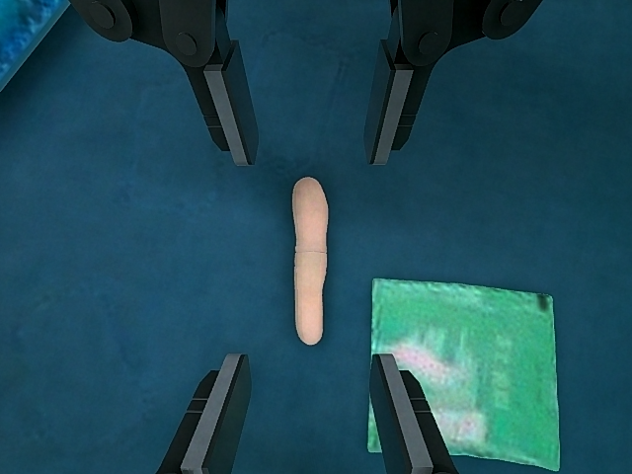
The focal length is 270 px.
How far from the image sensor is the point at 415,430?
72 millimetres

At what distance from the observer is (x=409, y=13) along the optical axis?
6.6cm

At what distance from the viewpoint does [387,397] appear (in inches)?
3.18

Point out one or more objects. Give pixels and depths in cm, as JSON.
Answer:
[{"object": "peach rounded cylinder", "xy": [315, 270], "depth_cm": 13.6}]

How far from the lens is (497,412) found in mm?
136

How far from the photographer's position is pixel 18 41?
0.150m

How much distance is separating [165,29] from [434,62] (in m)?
0.075

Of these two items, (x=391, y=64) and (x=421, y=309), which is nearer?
(x=391, y=64)

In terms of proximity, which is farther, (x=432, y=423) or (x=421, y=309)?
(x=421, y=309)

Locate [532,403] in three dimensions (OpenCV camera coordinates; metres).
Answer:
(0.112, 0.086, 0.138)

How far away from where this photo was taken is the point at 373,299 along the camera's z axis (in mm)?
146

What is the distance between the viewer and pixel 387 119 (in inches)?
3.56

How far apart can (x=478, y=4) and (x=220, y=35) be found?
70mm

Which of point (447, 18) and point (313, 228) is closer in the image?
point (447, 18)

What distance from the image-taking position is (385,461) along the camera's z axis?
83 millimetres

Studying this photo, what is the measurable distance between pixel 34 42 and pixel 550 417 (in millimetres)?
357

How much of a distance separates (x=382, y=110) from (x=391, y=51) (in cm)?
1.6

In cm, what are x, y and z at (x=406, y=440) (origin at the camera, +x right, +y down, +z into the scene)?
(2.4, 5.3, 7.0)
